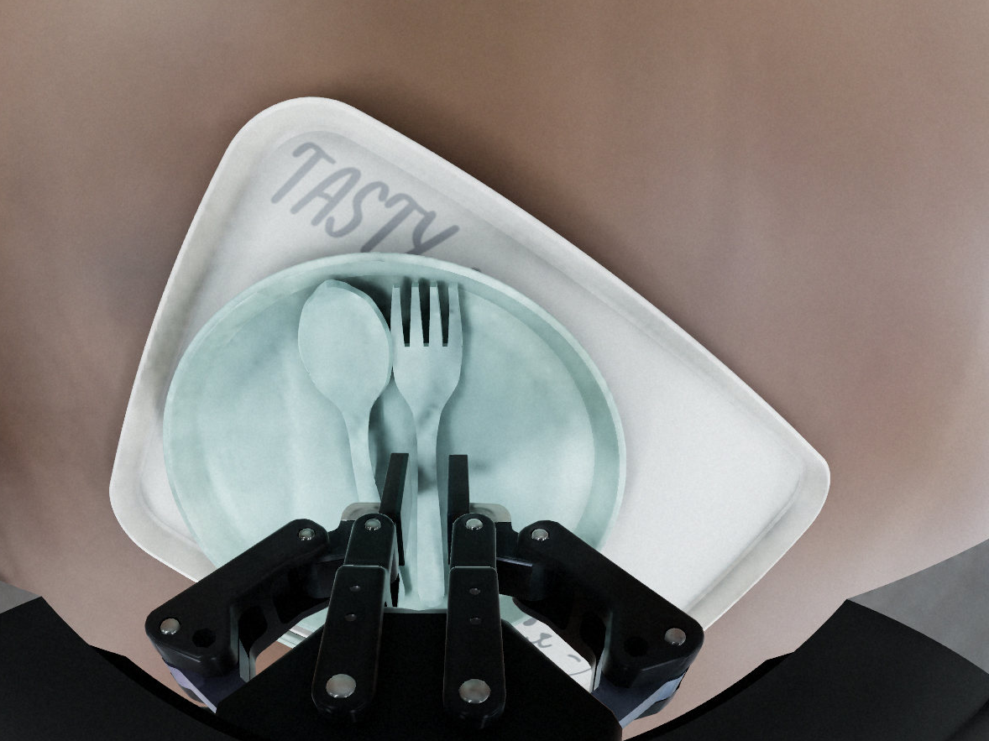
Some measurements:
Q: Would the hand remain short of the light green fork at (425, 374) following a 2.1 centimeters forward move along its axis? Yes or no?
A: No.
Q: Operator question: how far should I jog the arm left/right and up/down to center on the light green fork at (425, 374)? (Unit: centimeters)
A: Left by 0.2 centimeters; up by 3.7 centimeters.
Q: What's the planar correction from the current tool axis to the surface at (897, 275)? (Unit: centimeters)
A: Right by 23.4 centimeters; up by 8.6 centimeters.
